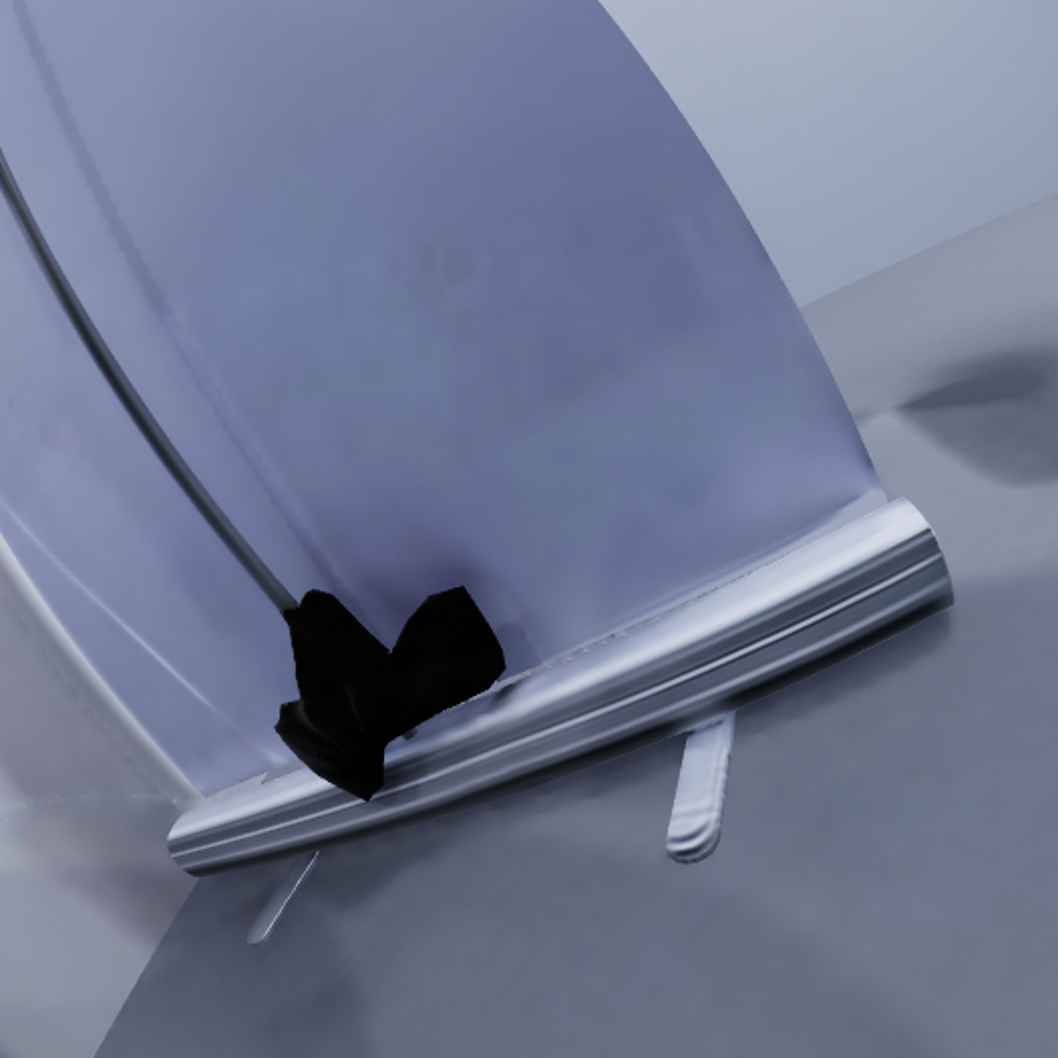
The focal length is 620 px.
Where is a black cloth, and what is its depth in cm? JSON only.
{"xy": [417, 684], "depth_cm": 43.8}
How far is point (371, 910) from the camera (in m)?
0.458
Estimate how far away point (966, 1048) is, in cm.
16.1
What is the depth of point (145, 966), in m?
0.520
